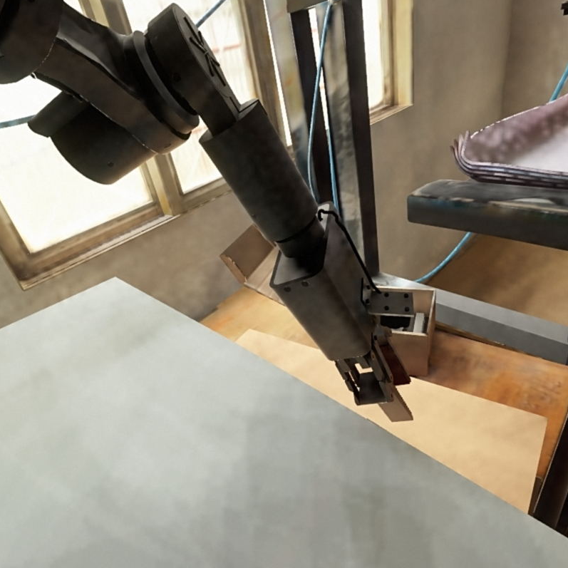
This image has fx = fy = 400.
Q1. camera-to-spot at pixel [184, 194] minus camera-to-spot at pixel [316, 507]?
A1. Around 30 in deeper.

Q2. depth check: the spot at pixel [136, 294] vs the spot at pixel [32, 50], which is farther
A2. I'd go with the spot at pixel [136, 294].

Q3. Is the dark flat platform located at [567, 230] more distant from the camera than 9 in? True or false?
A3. true

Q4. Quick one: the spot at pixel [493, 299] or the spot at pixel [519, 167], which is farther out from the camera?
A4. the spot at pixel [493, 299]

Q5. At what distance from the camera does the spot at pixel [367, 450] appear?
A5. The spot at pixel [367, 450] sits about 8 in away.

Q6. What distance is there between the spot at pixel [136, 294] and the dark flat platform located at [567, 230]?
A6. About 17 in apart.

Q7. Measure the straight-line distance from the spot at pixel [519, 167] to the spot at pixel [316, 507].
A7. roughly 18 in

